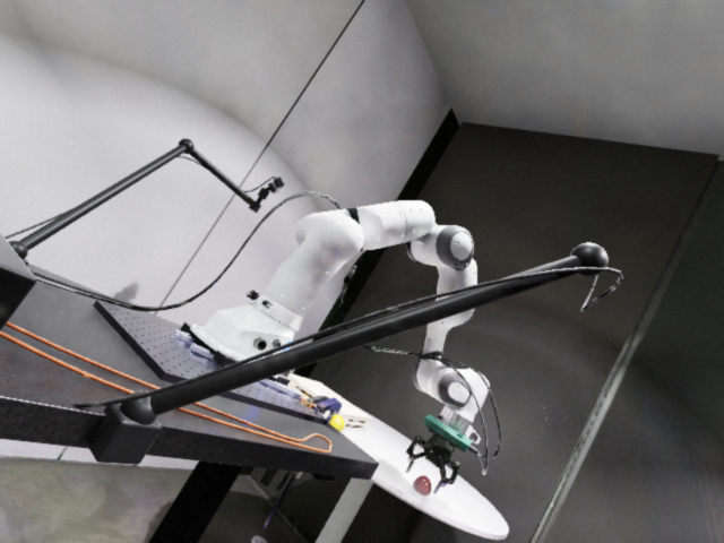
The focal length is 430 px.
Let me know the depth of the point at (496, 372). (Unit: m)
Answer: 2.12 m
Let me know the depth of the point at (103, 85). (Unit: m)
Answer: 1.41 m
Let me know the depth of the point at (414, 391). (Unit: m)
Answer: 2.28 m
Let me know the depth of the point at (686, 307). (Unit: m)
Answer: 1.85 m
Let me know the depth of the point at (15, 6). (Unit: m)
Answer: 1.20 m
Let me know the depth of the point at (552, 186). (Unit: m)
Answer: 2.39 m
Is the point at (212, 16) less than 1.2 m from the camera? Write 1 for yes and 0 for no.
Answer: 0
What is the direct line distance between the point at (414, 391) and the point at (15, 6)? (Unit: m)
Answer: 2.15 m
